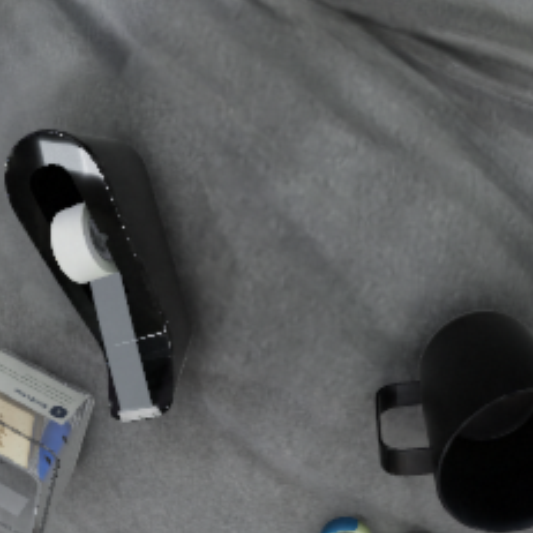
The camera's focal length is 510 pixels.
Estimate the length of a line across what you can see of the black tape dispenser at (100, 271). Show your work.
Physical span ≈ 6.6 cm
Opposite edges: (62, 290), (167, 240)
Apparent span = √((167 − 62)² + (290 − 240)²) = 116 px
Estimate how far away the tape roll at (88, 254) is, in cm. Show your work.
Physical span ≈ 3.8 cm
Opposite edges: (68, 207), (92, 279)
Apparent span = √((92 − 68)² + (279 − 207)²) = 76 px
Depth = focal length × physical span ÷ apparent span = 510 × 3.8 ÷ 76 = 25.5 cm
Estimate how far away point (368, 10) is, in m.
0.22
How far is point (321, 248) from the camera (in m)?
0.28
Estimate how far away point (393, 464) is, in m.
0.23
